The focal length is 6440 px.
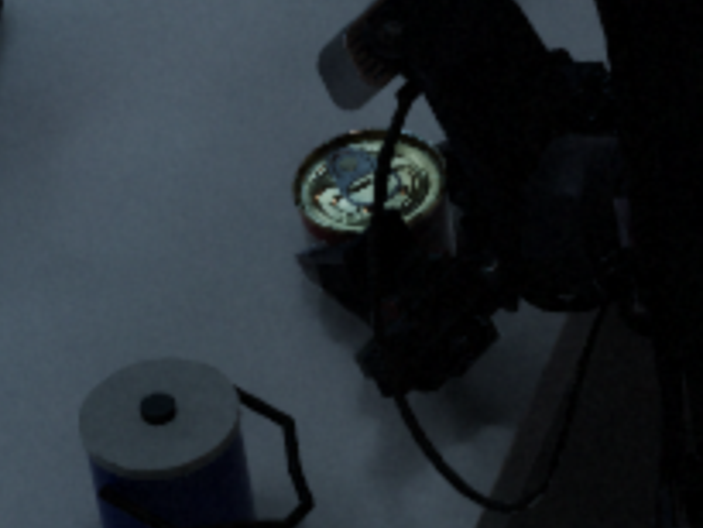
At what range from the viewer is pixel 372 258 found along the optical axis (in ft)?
7.013

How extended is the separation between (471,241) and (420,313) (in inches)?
1.51

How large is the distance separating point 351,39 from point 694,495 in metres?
0.255

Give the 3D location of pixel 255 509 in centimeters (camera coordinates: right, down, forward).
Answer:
(-3.2, 8.3, 216.6)

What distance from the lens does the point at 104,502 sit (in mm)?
2141

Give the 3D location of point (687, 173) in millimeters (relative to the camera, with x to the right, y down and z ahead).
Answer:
(98, -26, 1869)

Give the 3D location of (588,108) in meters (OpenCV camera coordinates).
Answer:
(0.081, -0.053, 2.206)

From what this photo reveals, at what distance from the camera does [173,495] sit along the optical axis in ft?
6.967

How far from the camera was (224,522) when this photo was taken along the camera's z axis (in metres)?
2.116

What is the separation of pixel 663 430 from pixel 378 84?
244mm

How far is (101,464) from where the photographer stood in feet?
6.968

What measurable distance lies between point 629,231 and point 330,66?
0.494 feet

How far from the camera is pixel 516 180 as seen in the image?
84.98 inches

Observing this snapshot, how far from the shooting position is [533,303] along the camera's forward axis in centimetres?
217.4

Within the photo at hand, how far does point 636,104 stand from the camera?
1.864 metres

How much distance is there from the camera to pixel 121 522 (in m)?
2.140
